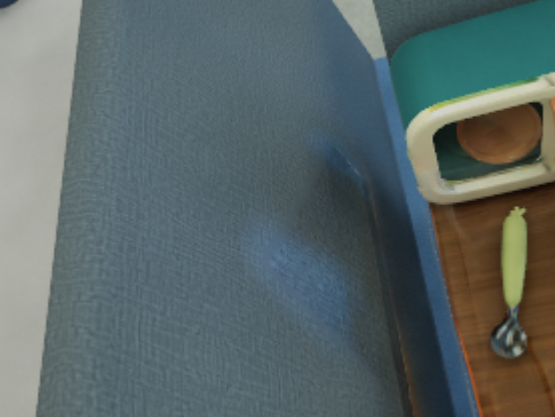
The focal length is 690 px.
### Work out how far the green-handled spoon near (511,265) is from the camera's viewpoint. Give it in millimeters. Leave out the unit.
627

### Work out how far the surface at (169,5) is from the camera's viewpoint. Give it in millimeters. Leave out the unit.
789

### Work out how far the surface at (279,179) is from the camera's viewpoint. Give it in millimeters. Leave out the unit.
710

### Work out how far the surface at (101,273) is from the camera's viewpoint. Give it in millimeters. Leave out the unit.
582

